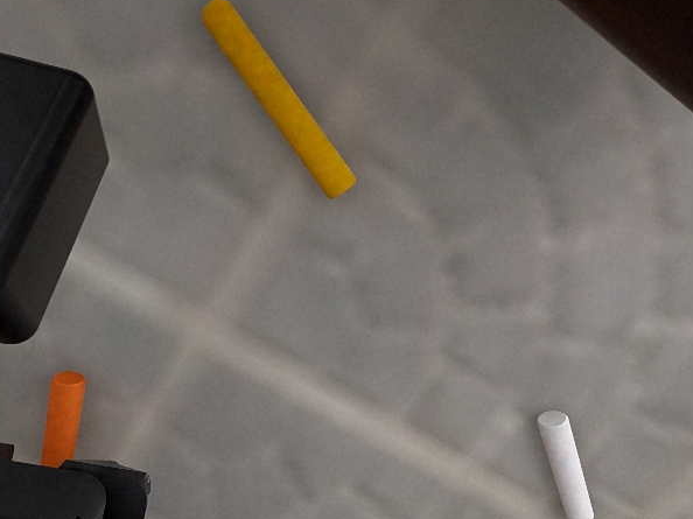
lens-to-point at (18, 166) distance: 6.5 centimetres
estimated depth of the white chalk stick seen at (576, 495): 19.6 centimetres
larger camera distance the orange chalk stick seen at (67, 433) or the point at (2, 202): the orange chalk stick seen at (67, 433)
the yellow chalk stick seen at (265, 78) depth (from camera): 14.8 centimetres
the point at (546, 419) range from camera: 19.3 centimetres
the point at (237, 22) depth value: 14.5 centimetres
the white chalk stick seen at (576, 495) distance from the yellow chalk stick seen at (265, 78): 19.2 centimetres
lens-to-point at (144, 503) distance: 10.3 centimetres
